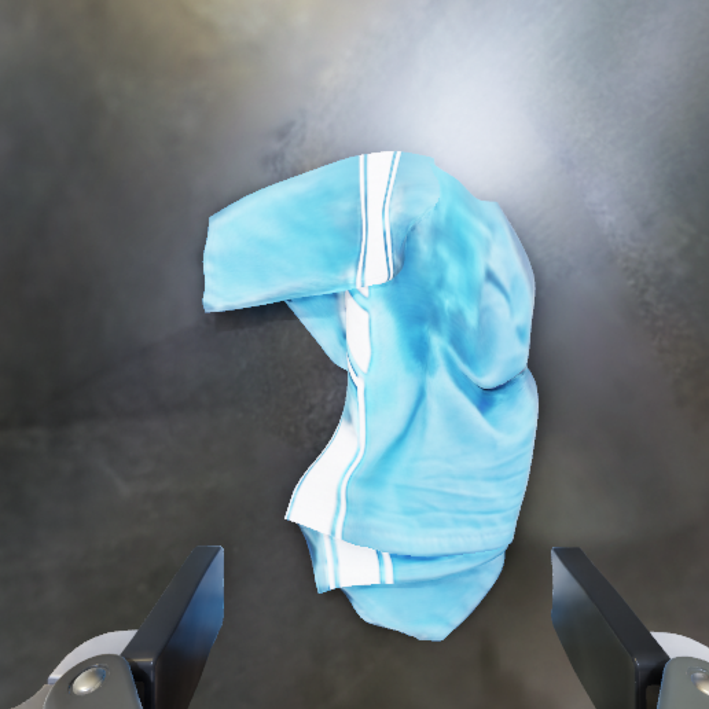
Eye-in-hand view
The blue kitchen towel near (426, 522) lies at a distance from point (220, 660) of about 17.8 centimetres.
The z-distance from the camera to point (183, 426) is 32.6 centimetres.
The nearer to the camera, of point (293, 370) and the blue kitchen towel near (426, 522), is the blue kitchen towel near (426, 522).
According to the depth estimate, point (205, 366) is 32.1 centimetres from the camera.
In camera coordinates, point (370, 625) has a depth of 30.7 centimetres.
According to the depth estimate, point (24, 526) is 35.2 centimetres from the camera.
